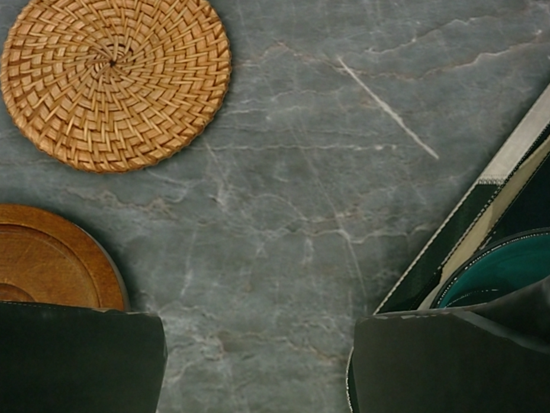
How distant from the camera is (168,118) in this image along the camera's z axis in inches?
10.58

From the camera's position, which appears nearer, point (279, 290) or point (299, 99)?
point (279, 290)

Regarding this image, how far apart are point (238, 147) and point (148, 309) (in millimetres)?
84

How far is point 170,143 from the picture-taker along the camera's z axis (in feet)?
0.87

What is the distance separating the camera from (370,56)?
0.29 metres

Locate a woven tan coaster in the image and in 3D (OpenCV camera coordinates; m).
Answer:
[127, 111], at (-0.068, -0.044, 0.270)

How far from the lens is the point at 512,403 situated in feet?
0.13

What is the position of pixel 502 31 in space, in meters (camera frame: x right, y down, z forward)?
(0.114, -0.088, 0.290)

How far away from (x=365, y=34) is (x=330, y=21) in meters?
0.02

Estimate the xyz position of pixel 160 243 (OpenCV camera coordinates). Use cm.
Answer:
(-5.1, 1.6, 26.0)

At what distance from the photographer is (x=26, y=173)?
269mm

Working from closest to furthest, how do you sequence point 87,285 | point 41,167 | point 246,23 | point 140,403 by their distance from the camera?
point 140,403 < point 87,285 < point 41,167 < point 246,23

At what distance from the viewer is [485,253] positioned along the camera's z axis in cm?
16.9

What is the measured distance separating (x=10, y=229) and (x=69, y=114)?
5.8 cm

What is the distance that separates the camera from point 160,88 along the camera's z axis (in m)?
0.27

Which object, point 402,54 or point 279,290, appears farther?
point 402,54

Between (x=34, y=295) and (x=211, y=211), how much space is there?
8.2cm

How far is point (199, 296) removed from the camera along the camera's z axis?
25.4cm
